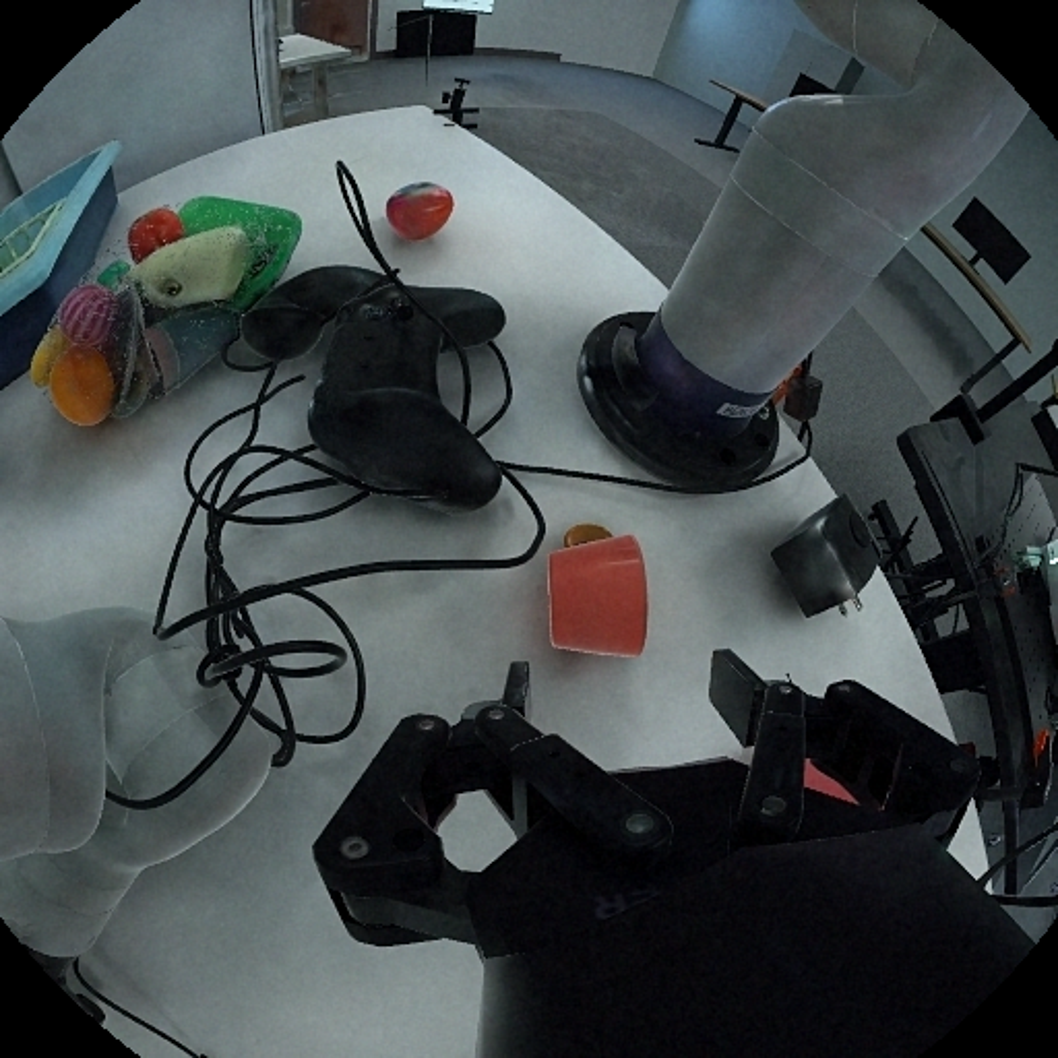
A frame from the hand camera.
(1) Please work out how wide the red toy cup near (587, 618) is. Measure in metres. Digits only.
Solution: 0.041
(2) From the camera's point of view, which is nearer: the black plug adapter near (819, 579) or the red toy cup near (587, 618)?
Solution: red toy cup
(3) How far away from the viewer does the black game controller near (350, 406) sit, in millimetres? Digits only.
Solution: 201
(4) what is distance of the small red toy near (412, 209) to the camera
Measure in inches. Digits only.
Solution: 11.8
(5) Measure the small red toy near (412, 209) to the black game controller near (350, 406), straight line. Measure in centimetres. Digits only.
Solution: 22.5
